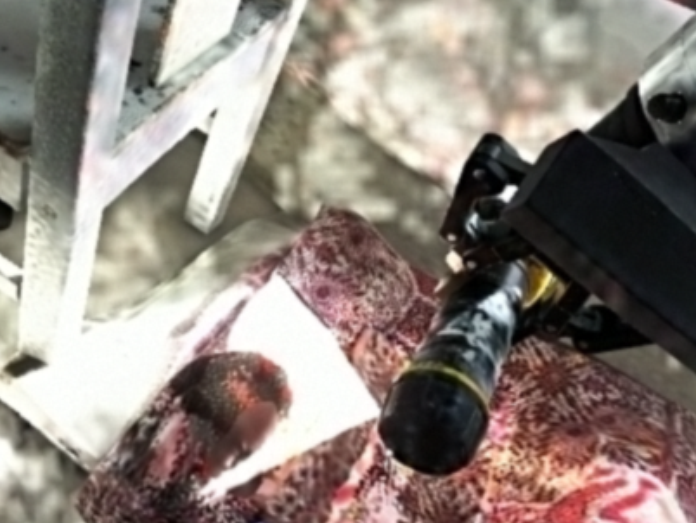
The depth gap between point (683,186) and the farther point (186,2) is 5.0 in.
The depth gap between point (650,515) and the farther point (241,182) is 14.1 in.
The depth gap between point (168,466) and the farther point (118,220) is 9.2 in.
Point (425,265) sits 30.1 in from the camera.
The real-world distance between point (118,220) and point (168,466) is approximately 11.8 in.
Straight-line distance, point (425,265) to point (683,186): 19.1 in.
